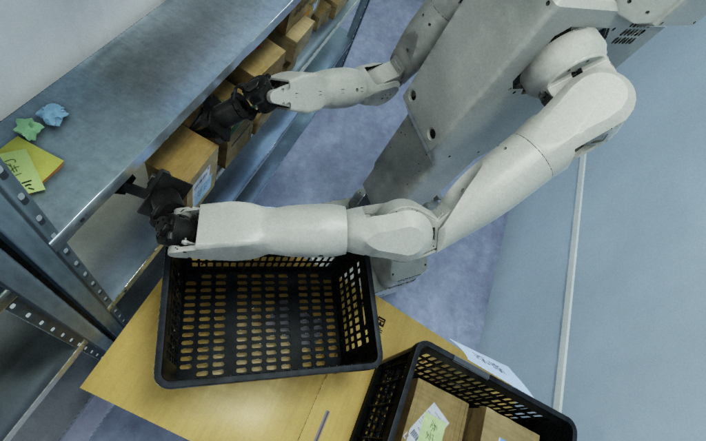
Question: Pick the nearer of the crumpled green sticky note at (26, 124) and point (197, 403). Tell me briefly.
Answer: The crumpled green sticky note at (26, 124) is closest.

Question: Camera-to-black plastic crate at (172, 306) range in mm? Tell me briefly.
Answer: About 863 mm from the camera.

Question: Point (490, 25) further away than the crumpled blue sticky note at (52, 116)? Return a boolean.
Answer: True

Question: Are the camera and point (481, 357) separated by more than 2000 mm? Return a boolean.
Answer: False

